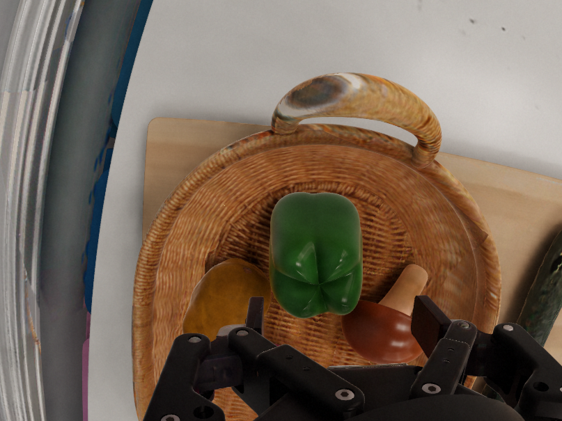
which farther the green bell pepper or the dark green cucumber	dark green cucumber
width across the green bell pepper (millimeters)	63
